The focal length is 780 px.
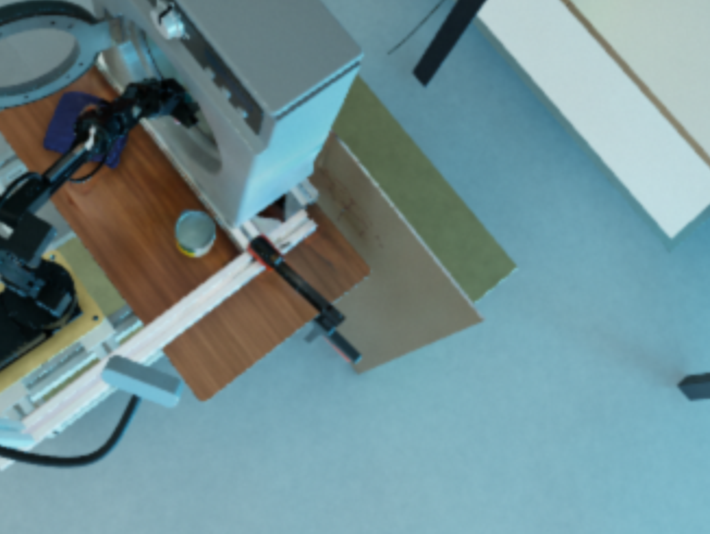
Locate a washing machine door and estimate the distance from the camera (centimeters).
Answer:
(53,33), 107.0 centimeters

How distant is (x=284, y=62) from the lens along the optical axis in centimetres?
88.9

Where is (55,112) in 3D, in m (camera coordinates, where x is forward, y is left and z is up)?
(1.299, 0.515, 0.266)

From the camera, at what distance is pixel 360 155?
1575 millimetres

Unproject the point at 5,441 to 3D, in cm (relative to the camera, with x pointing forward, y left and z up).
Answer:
(96.3, 43.8, -21.9)

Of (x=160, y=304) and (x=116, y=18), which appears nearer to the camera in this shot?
(x=116, y=18)

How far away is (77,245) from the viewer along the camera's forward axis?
6.096 ft

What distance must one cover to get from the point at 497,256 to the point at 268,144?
759 millimetres

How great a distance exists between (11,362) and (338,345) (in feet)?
1.755

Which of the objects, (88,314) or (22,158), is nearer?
(88,314)

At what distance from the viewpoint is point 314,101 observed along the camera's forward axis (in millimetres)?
917

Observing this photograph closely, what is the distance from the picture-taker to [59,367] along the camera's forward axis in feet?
4.096

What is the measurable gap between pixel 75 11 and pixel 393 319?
83.5 cm

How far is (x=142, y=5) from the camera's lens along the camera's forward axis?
973 millimetres

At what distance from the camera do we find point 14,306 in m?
1.093

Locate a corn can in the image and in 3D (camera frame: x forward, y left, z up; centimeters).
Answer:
[197, 229], at (126.4, 25.9, 6.0)

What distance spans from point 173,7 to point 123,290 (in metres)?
0.528

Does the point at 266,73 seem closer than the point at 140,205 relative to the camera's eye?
Yes

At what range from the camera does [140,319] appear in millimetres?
1263
